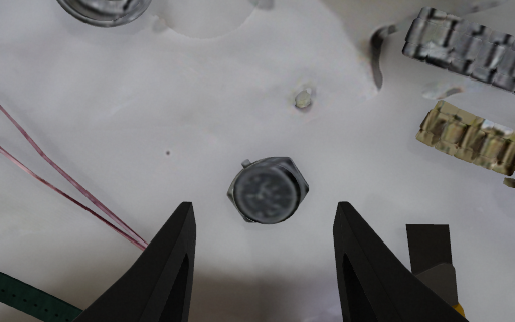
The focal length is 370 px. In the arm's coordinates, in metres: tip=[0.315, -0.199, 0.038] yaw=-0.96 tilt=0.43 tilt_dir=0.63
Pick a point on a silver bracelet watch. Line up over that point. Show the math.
Silver bracelet watch: pixel (487, 55)
Spot straight below the gripper: (264, 187)
Offset right in the picture ≈ 0.074 m
Offset up in the picture ≈ 0.047 m
Picture right, in the arm's axes = (cos(yaw), sin(yaw)) = (cos(-0.96), sin(-0.96)) = (0.574, -0.819)
Picture up, in the arm's axes = (-sin(yaw), cos(yaw)) = (0.819, 0.574)
Move = offset right × picture right + offset up × picture up = 0.074 × (0.574, -0.819) + 0.047 × (0.819, 0.574) = (0.081, -0.034) m
New position = tip + move = (0.315, -0.199) + (0.081, -0.034) = (0.396, -0.233) m
Distance to move = √(0.081² + (-0.034)²) = 0.088 m
Lined up before moving (within 0.02 m)? 0.088 ≥ 0.02, so no
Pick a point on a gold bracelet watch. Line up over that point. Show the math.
Gold bracelet watch: pixel (483, 145)
Spot straight below the gripper: (264, 187)
Offset right in the picture ≈ 0.079 m
Offset up in the picture ≈ 0.015 m
Picture right, in the arm's axes = (cos(yaw), sin(yaw)) = (cos(-0.96), sin(-0.96)) = (0.574, -0.819)
Picture up, in the arm's axes = (-sin(yaw), cos(yaw)) = (0.819, 0.574)
Move = offset right × picture right + offset up × picture up = 0.079 × (0.574, -0.819) + 0.015 × (0.819, 0.574) = (0.058, -0.056) m
New position = tip + move = (0.315, -0.199) + (0.058, -0.056) = (0.373, -0.255) m
Distance to move = √(0.058² + (-0.056)²) = 0.081 m
Lined up before moving (within 0.02 m)? 0.081 ≥ 0.02, so no
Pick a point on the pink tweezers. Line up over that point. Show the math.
Pink tweezers: pixel (137, 244)
Spot straight below the gripper: (264, 187)
Offset right in the picture ≈ -0.051 m
Offset up in the picture ≈ -0.025 m
Picture right, in the arm's axes = (cos(yaw), sin(yaw)) = (cos(-0.96), sin(-0.96)) = (0.574, -0.819)
Picture up, in the arm's axes = (-sin(yaw), cos(yaw)) = (0.819, 0.574)
Move = offset right × picture right + offset up × picture up = -0.051 × (0.574, -0.819) + (-0.025) × (0.819, 0.574) = (-0.050, 0.027) m
New position = tip + move = (0.315, -0.199) + (-0.050, 0.027) = (0.265, -0.172) m
Distance to move = √((-0.050)² + 0.027²) = 0.057 m
Lined up before moving (within 0.02 m)? 0.057 ≥ 0.02, so no
